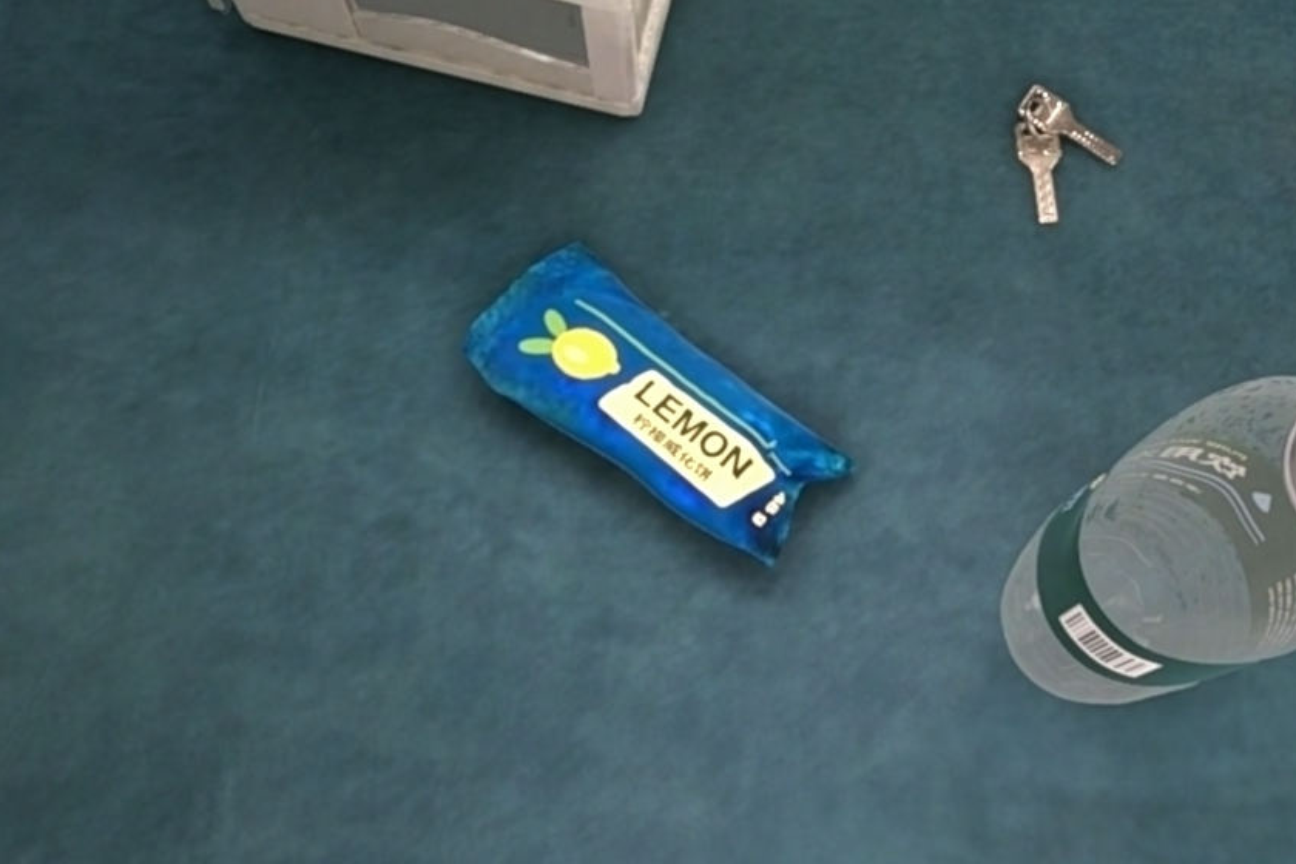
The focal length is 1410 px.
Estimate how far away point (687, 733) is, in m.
0.45
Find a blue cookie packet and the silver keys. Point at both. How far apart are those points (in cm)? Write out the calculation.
Blue cookie packet: pixel (636, 394), depth ≈ 45.5 cm
Silver keys: pixel (1057, 113), depth ≈ 53.2 cm
Offset across the image ≈ 18.7 cm
Depth offset = 53.2 - 45.5 = 7.7 cm
Distance = √(offset across the image² + depth offset²) = √(18.7² + 7.7²) = 20.2 cm
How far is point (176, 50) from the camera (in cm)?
50.7
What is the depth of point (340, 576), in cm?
45.5
